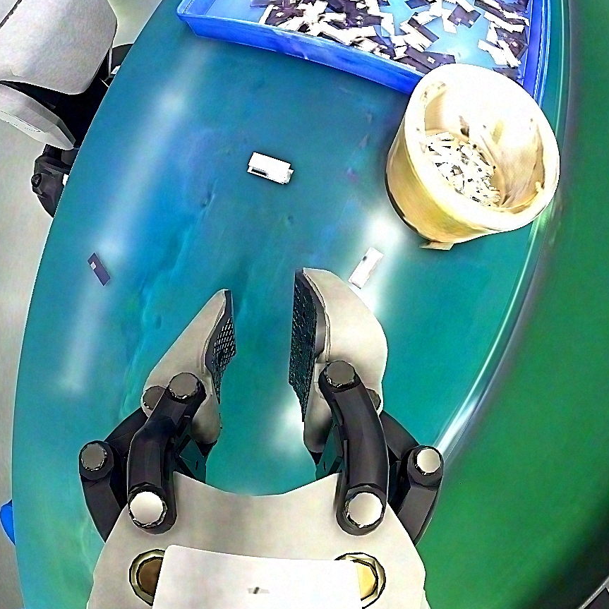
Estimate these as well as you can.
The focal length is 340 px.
Input: How far is the beige pot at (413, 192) in front of your fingers, counting only the gripper's forward direction? Say it as you would aloud.
Output: Ninety-one millimetres.
Input: Right or left: which way to slide the gripper toward the beige pot?
Output: Right.
Input: What's the remaining forward stroke to the flat rectangular tile at (369, 267)? Say it as you would aloud.
Output: One hundred seven millimetres.
Input: How far forward along the approach axis does the blue tray at (205, 3) sit relative to the gripper's fingertips? Say it as you would aloud.
Output: Three hundred one millimetres.
Input: By how much should the gripper move forward to bring its tips level with the spot at pixel (147, 93)? Say it as you would aloud.
Output: Two hundred fifty-nine millimetres.
Input: Tool tip moves 510 millimetres along its heading. Still short of the spot at pixel (356, 29) afterwards? Return a boolean.
Output: False
Input: Where does the flat rectangular tile at (369, 267) sit laterally compared with the fingertips? Say it as you would aloud.
Output: Eighty-two millimetres to the right.
Input: How much reach is still needed along the approach axis to get level with the spot at pixel (365, 81)? Say it as you would aloud.
Output: Two hundred twenty-one millimetres.
